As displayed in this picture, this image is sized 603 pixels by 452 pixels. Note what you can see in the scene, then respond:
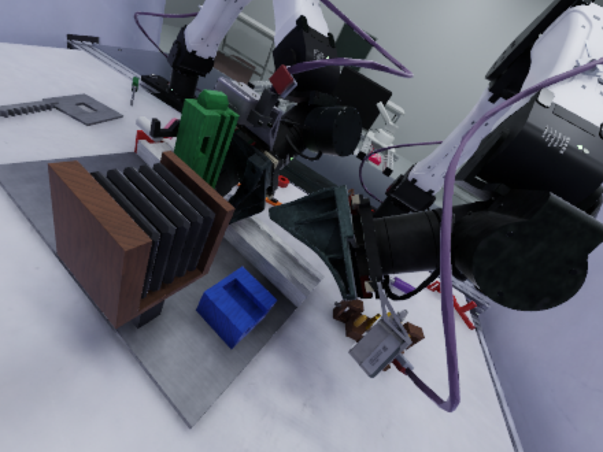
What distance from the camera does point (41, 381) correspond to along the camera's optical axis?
0.191 meters

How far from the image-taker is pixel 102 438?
18.7 centimetres

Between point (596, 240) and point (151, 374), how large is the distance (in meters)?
0.324

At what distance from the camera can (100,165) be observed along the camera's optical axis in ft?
1.199

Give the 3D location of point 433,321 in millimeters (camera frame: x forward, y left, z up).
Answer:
(495, -234, -172)

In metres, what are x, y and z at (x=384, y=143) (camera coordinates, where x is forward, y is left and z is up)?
(1.285, -0.386, 0.402)

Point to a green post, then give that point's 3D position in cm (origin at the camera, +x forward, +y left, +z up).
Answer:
[208, 134], at (21.7, 8.1, 7.8)

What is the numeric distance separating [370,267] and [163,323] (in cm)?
21.0

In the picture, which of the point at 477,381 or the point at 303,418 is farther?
the point at 477,381

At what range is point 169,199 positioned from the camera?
166 mm

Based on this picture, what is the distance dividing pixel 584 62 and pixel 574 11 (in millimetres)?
94

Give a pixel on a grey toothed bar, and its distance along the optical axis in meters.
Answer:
(76, 100), 0.451 meters

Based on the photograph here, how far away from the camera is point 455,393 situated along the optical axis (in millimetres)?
160

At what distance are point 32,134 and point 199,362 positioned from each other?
0.412 m

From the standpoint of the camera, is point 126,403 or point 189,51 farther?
point 189,51

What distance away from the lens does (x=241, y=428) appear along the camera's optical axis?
23.6 cm

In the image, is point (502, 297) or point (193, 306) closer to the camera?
point (502, 297)

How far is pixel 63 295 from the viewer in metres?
0.237

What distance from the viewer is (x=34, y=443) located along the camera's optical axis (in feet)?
0.556
